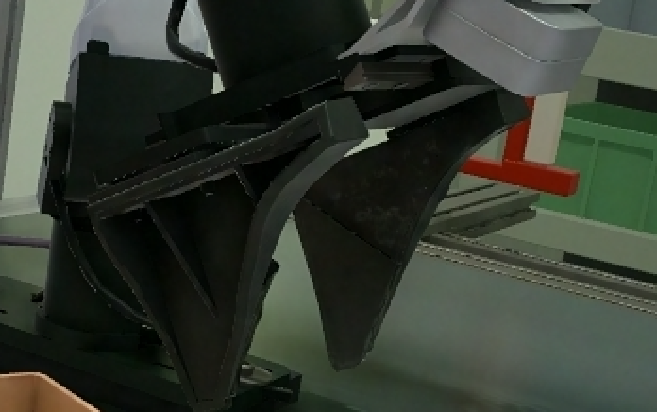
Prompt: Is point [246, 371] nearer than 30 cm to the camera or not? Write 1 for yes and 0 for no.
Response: 0

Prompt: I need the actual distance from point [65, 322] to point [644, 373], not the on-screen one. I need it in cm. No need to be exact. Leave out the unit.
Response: 41

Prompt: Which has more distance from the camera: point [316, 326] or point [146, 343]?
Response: point [316, 326]

